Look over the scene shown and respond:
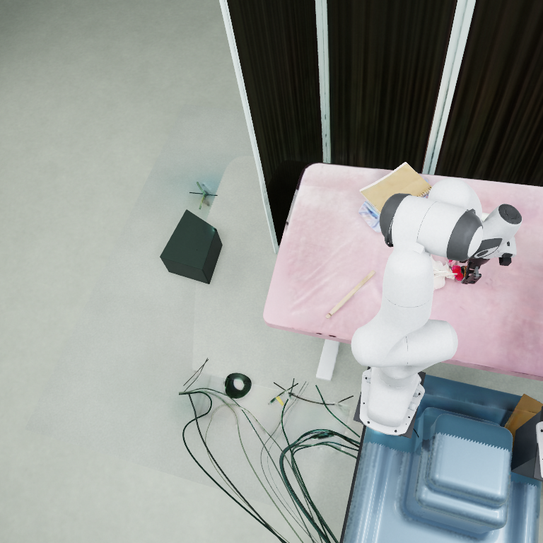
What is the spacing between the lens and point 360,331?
1292mm

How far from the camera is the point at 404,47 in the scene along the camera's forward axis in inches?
81.04

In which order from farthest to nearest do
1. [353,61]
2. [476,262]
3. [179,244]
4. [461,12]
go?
[179,244], [353,61], [461,12], [476,262]

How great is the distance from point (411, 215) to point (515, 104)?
128.8cm

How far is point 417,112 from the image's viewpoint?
2.292 meters

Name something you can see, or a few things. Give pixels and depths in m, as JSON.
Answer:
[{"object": "blue package", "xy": [370, 215], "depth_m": 1.823}, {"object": "wooden stick", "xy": [341, 302], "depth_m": 1.738}, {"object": "dark box", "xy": [193, 261], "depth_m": 2.577}]

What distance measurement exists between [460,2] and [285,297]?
1.168 metres

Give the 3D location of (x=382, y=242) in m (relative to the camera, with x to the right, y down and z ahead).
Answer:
(0.387, -0.103, 1.842)

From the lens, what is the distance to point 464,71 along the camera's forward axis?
2040 millimetres

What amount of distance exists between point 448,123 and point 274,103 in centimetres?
79.0

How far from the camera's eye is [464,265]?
5.774 feet

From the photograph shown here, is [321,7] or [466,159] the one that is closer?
[321,7]

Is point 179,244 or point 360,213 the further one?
point 179,244

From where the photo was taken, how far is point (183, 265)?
259.3 centimetres

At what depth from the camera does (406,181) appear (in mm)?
1830

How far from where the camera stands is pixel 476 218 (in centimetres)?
106.7

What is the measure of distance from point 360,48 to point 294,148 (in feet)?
1.654

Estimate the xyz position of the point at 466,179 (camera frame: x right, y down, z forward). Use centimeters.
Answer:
(71.2, -33.5, 192.6)
